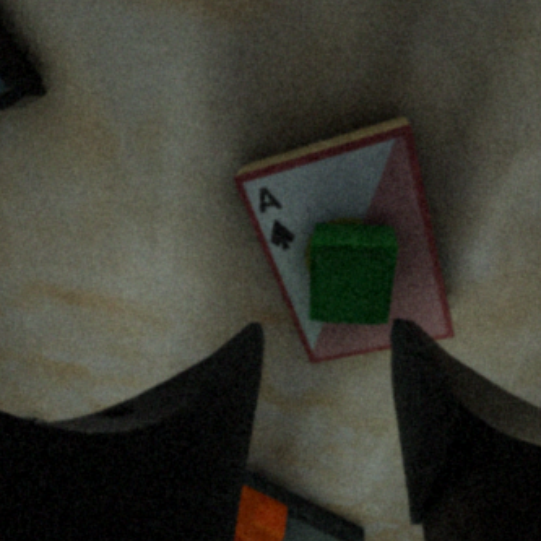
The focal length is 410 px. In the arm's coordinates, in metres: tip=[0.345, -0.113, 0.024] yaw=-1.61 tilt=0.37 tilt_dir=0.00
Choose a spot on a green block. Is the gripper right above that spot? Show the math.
Green block: at (340, 254)
Going straight down, the gripper lands at: (333, 306)
Error right in the image ~ 0.002 m
Error up in the image ~ 0.019 m
Image right, in the arm's axes = (cos(yaw), sin(yaw)) = (cos(-1.61), sin(-1.61)) = (-0.039, -0.999)
Image up, in the arm's axes = (-sin(yaw), cos(yaw)) = (0.999, -0.039)
Move = error right * image right + error up * image up = 0.002 * (-0.039, -0.999) + 0.019 * (0.999, -0.039) = (0.019, -0.003) m
Target = tip + move = (0.345, -0.113) + (0.019, -0.003) = (0.364, -0.116) m
Distance to move = sqrt(0.019**2 + (-0.003)**2) = 0.019 m
Lined up (within 0.02 m)? 0.019 < 0.02, so yes
